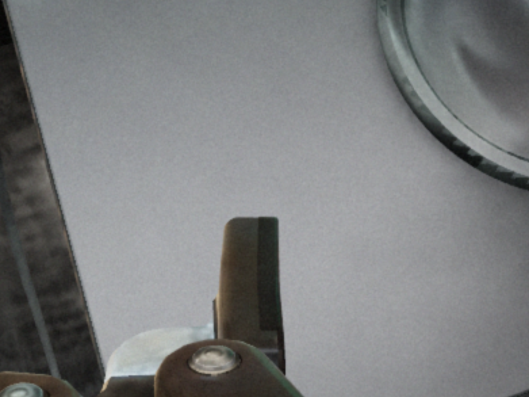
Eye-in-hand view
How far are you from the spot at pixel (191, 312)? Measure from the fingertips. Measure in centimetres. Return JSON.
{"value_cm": 18.1}
